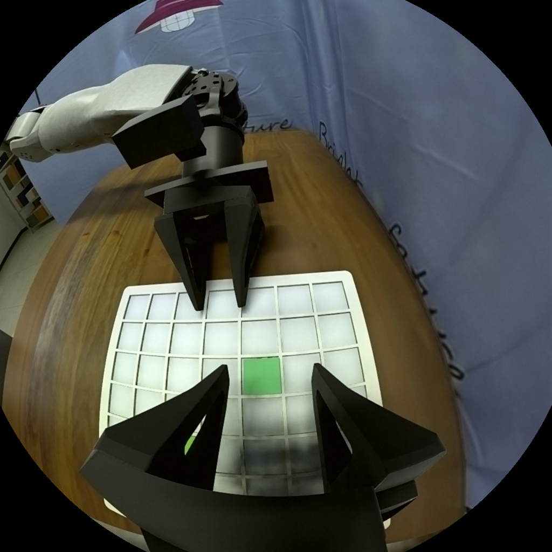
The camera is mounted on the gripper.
For this image, determine the depth of the spot at column 195, row 108. I need it in centimeters. -> 7.9cm
If I'm looking through this camera, how far away is the spot at column 105, row 187? I need it in centimeters. -> 36.1cm
Let me know the depth of the green square tile at column 259, row 378. I need it in centimeters. -> 13.2cm
Which object lies further away from the lens, the spot at column 80, row 342 or the spot at column 453, row 394? -> the spot at column 80, row 342
i need the depth for the spot at column 124, row 267
I need it in centimeters. -> 20.5cm
how far away is the spot at column 411, row 281 from the camera in this shot
I need it in centimeters. -> 17.9cm
Could you work out the distance between the spot at column 411, row 281 and the green square tile at column 259, row 378? I need it in centimeters. -> 16.5cm
Tell me how far into the scene the spot at column 404, row 326 sits, measured from the camera. I need it in centimeters. -> 15.3cm
